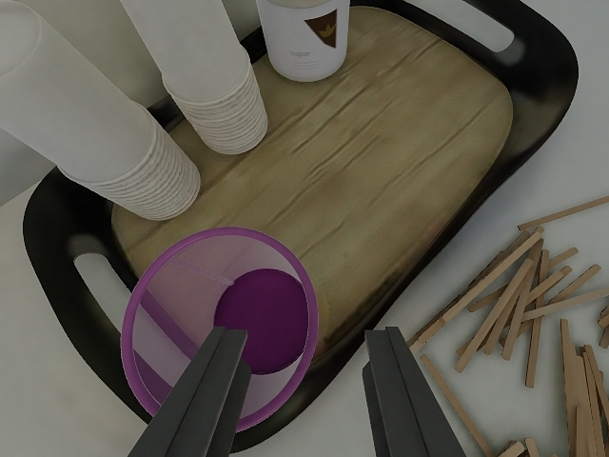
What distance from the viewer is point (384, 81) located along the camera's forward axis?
28.3 centimetres

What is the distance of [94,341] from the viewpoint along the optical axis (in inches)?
7.52

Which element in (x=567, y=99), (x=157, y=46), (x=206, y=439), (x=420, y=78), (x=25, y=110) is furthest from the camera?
(x=420, y=78)

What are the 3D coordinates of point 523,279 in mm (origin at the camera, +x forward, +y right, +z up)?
(208, 174, -40)

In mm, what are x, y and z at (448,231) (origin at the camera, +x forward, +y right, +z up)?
(214, 116, -3)

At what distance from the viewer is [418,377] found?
77 mm

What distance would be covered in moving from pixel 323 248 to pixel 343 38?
20.4cm

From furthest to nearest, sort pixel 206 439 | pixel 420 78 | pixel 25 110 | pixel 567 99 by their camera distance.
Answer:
pixel 420 78 > pixel 567 99 > pixel 25 110 > pixel 206 439

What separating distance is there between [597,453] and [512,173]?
7.83 inches

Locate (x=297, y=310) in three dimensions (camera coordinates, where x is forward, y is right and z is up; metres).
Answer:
(0.219, -0.005, -0.065)

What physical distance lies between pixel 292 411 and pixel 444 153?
0.244 meters

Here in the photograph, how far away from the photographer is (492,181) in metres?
0.224

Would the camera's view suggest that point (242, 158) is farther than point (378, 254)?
Yes

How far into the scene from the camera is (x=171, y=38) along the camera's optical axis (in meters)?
0.165

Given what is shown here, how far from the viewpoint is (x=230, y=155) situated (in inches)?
10.65

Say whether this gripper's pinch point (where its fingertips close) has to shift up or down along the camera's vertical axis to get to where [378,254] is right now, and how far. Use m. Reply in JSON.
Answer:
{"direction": "up", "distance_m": 0.024}

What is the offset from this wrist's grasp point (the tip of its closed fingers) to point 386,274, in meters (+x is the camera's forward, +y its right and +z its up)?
(0.119, 0.067, 0.008)

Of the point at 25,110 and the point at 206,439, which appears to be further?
the point at 25,110

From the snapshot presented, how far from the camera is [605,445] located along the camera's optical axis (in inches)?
6.82

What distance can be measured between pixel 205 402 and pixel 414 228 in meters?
0.205

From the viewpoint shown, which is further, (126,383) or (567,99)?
(567,99)

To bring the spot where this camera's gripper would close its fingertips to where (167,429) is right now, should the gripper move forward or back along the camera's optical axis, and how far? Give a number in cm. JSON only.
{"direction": "back", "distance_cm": 3.7}

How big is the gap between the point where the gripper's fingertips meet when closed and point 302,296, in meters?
0.118

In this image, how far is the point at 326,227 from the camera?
24.0cm

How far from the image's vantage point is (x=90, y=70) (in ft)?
0.497

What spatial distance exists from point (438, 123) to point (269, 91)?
0.173 metres

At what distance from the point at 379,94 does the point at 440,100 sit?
6.1 centimetres
